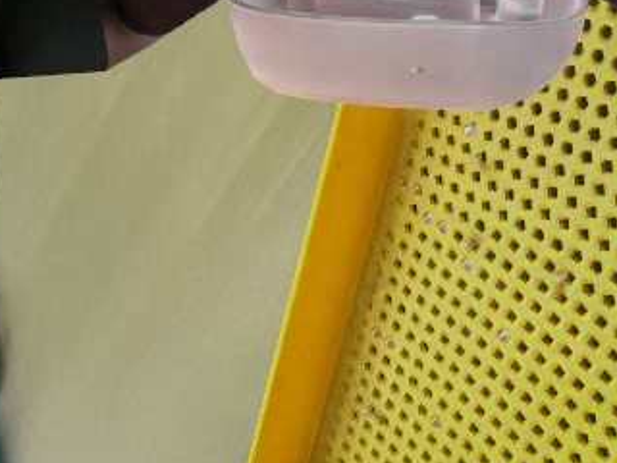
The plastic housing @ (353,14) appears at a camera distance of 13.4 cm.
The vector from the plastic housing @ (353,14) to the point at (357,195) has a length of 16.2 cm.
Comparing the point at (492,78) with the point at (457,205), the nearer to the camera is the point at (492,78).
The point at (531,188) appears at a camera distance of 25.5 cm.
The estimated distance from the yellow perforated tray @ (359,255) to the point at (558,309) is 8.2 cm.
The yellow perforated tray @ (359,255) appears at a camera distance of 30.9 cm.
The picture puts the point at (558,309) at a depth of 25.1 cm.
